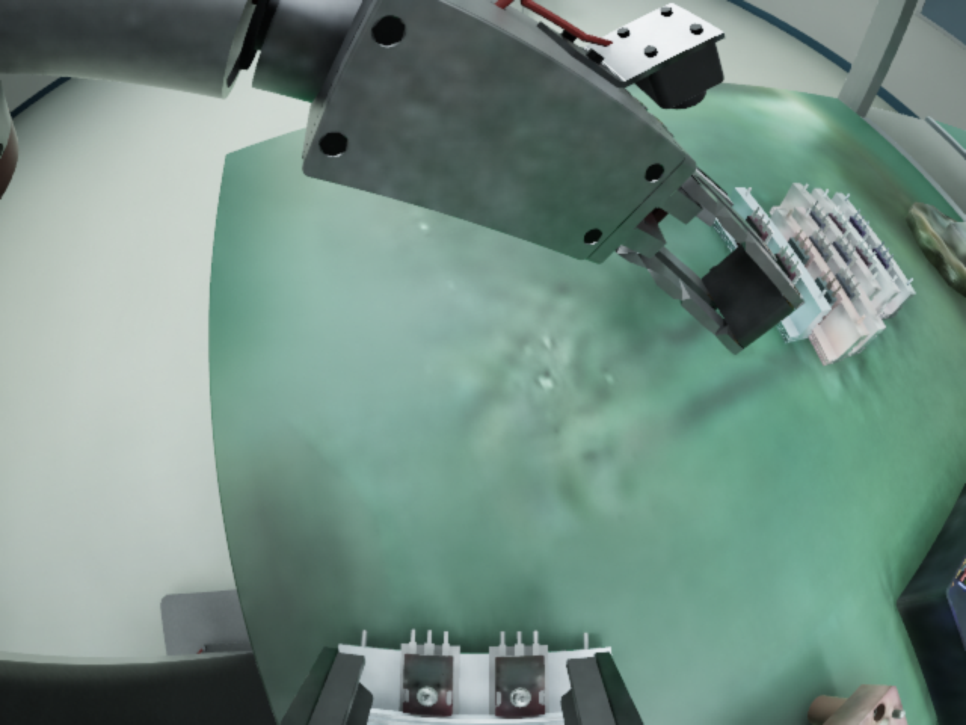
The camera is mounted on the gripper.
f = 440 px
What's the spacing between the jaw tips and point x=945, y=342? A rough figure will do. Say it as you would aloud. fifteen inches
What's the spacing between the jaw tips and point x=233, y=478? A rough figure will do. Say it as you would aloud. five inches
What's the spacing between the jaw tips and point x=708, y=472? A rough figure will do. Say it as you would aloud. five inches
